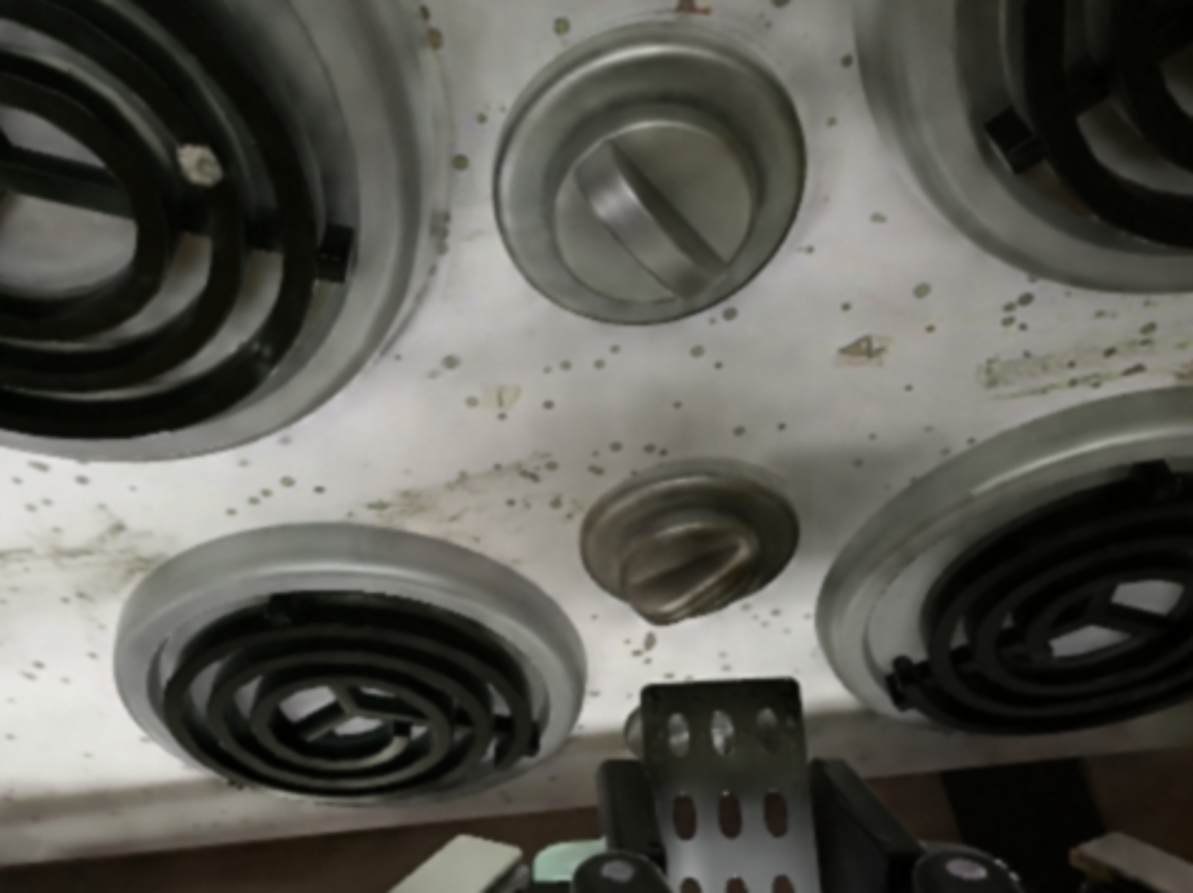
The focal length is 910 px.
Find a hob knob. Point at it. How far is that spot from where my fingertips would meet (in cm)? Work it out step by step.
Where the fingertips would meet: at (723, 806), depth: about 16.3 cm
Hob knob: at (657, 208), depth: about 14.3 cm
Ahead = object depth - fingertip depth = 14.3 - 16.3 = -2.0 cm
Right of the fingertips: about -1.4 cm
Down from the fingertips: about -10.0 cm
Distance = sqrt(ahead^2 + right^2 + down^2) = sqrt((-2.0)^2 + (-1.4)^2 + (-10.0)^2) = 10.3 cm
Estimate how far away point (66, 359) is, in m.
0.17
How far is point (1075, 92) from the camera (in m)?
0.13
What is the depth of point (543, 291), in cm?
17.0
